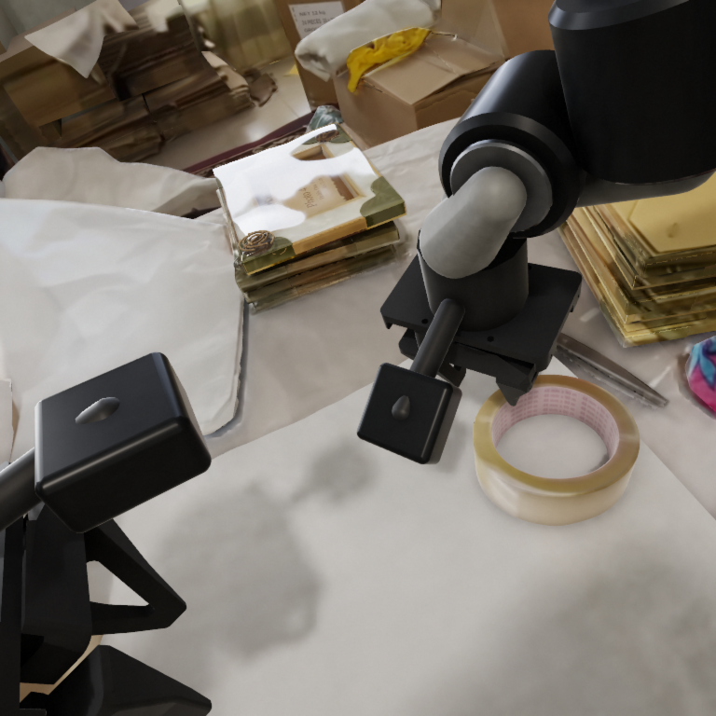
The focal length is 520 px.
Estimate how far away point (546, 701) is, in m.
0.309
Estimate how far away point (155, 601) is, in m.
0.235
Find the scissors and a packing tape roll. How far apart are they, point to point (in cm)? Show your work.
Scissors: at (586, 355), depth ~ 46.3 cm
Packing tape roll: at (598, 485), depth ~ 33.8 cm
Offset across the image ~ 9.7 cm
Depth offset = 46.3 - 33.8 = 12.5 cm
Distance = sqrt(offset across the image**2 + depth offset**2) = sqrt(9.7**2 + 12.5**2) = 15.8 cm
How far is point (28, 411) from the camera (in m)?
0.551
